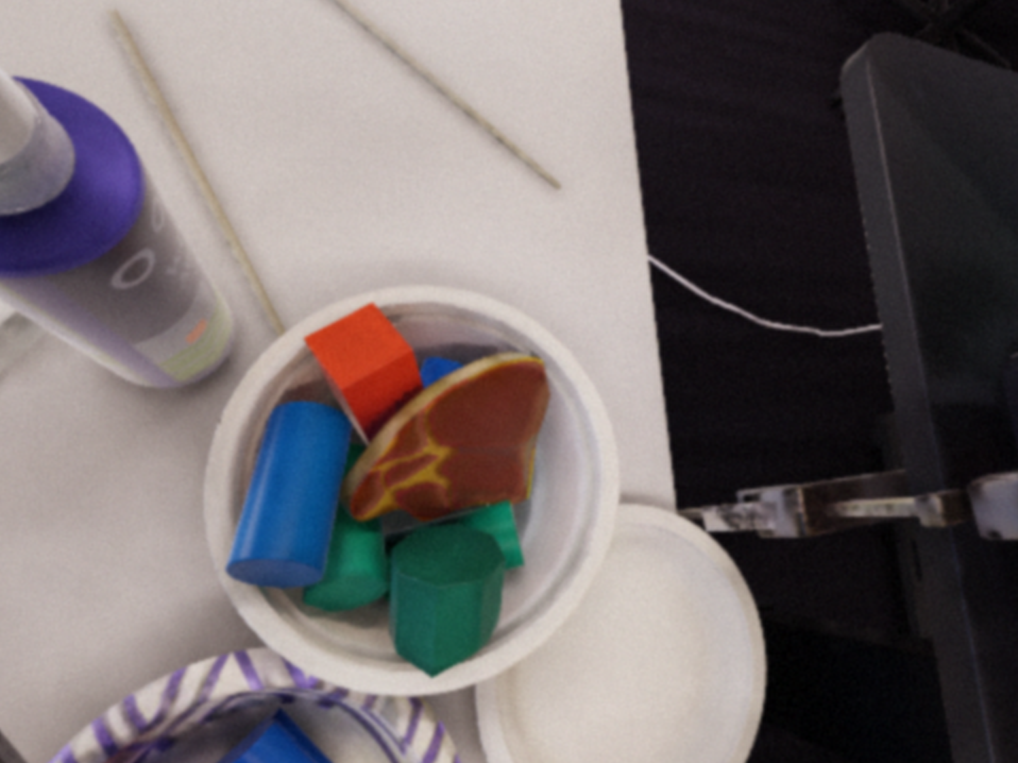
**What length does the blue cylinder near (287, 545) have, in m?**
0.063 meters

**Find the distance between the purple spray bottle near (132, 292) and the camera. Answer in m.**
0.171 meters

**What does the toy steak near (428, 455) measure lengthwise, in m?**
0.080 meters

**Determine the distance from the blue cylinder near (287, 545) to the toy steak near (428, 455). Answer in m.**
0.059 meters

